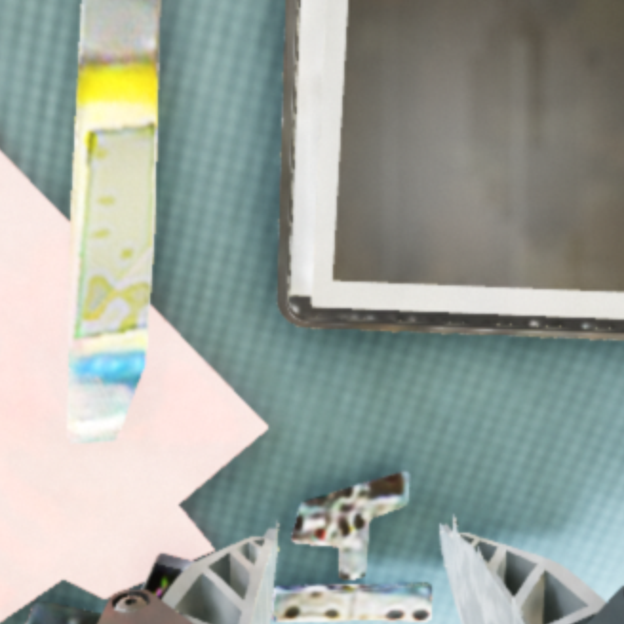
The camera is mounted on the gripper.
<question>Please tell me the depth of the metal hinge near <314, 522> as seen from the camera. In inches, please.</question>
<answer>7.5 inches</answer>
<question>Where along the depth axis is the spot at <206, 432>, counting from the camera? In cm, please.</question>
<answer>18.2 centimeters</answer>
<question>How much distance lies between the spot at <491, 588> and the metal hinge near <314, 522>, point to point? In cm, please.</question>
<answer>6.2 centimeters</answer>
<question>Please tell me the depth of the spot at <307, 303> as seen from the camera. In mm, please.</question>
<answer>169 millimeters</answer>
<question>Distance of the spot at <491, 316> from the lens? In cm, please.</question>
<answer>17.0 centimeters</answer>
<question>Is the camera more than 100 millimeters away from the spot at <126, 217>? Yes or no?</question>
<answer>Yes</answer>
